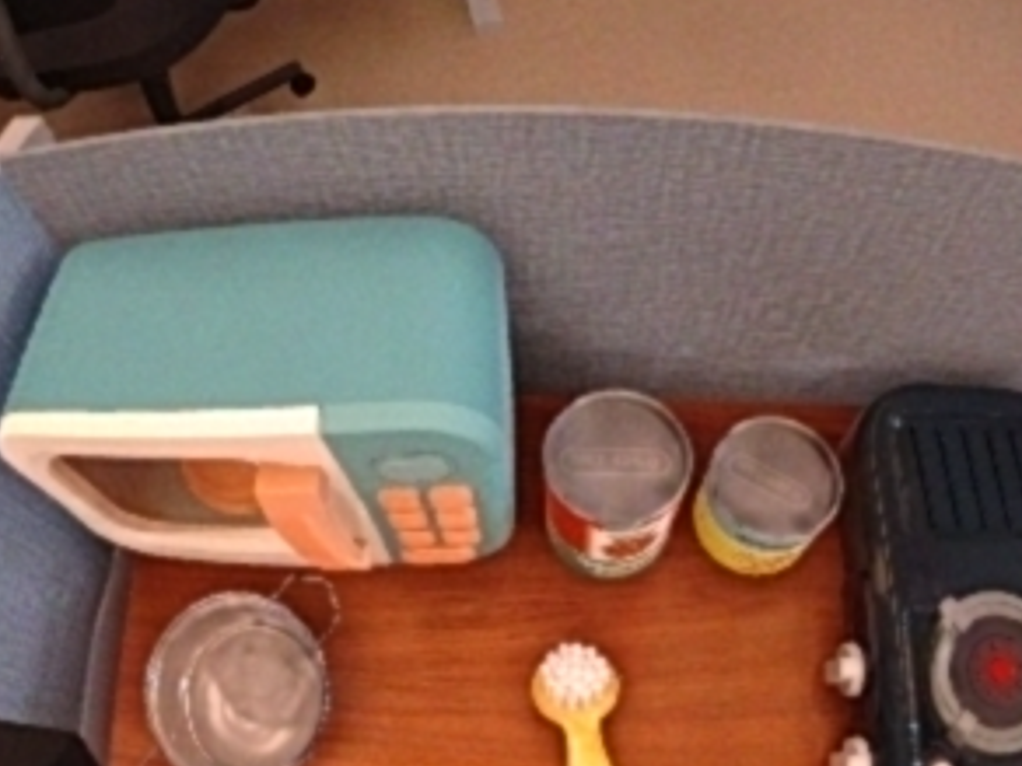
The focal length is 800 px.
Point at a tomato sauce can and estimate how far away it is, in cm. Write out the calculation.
Pixel: (568, 533)
Endpoints: (546, 524), (664, 540)
Size in pixels = sqrt((664 - 546)^2 + (540 - 524)^2) = 119 px
Actual size ≈ 5.7 cm
Distance from the camera = focal length * actual size / size in pixels = 800 * 5.7 / 119 = 38.3 cm
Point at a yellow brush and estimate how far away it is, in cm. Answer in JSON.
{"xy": [575, 680], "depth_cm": 35.8}
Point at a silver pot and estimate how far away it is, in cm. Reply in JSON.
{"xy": [201, 708], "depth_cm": 36.1}
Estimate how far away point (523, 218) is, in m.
0.33
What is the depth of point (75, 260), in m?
0.29
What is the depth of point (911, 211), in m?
0.32
